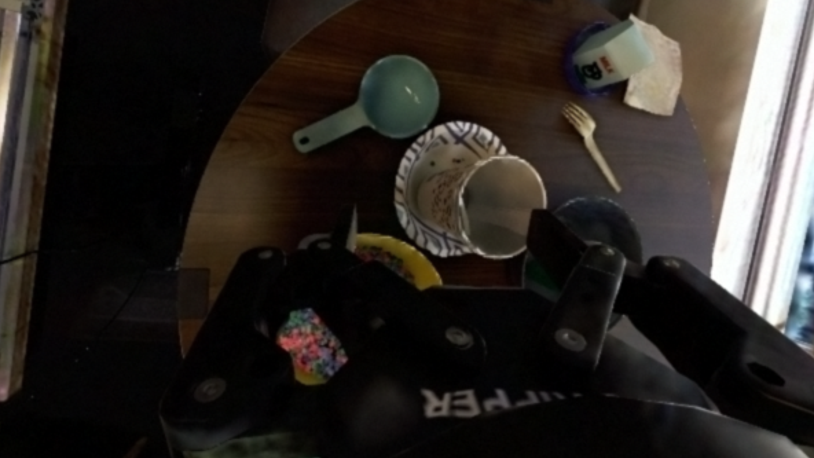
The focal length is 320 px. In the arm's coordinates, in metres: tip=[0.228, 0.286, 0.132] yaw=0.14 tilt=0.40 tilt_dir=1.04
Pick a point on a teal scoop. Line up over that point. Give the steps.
Teal scoop: pixel (407, 90)
Going straight down, the gripper lands at: (366, 189)
Offset right in the image ≈ 0.043 m
Offset up in the image ≈ 0.112 m
Image right, in the arm's axes = (cos(yaw), sin(yaw)) = (cos(0.14), sin(0.14)) = (0.990, 0.140)
Image up, in the arm's axes = (-sin(yaw), cos(yaw)) = (-0.140, 0.990)
Move = offset right × image right + offset up × image up = 0.043 × (0.990, 0.140) + 0.112 × (-0.140, 0.990) = (0.027, 0.117) m
Target = tip + move = (0.228, 0.286) + (0.027, 0.117) = (0.255, 0.403) m
Length of the move = √(0.027² + 0.117²) = 0.120 m
Lined up before moving (within 0.02 m)? 0.120 ≥ 0.02, so no
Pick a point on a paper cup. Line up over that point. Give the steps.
Paper cup: pixel (519, 182)
Going straight down, the gripper lands at: (366, 189)
Offset right in the image ≈ 0.125 m
Offset up in the image ≈ 0.015 m
Image right, in the arm's axes = (cos(yaw), sin(yaw)) = (cos(0.14), sin(0.14)) = (0.990, 0.140)
Image up, in the arm's axes = (-sin(yaw), cos(yaw)) = (-0.140, 0.990)
Move = offset right × image right + offset up × image up = 0.125 × (0.990, 0.140) + 0.015 × (-0.140, 0.990) = (0.122, 0.032) m
Target = tip + move = (0.228, 0.286) + (0.122, 0.032) = (0.350, 0.318) m
Length of the move = √(0.122² + 0.032²) = 0.126 m
Lined up before moving (within 0.02 m)? 0.126 ≥ 0.02, so no
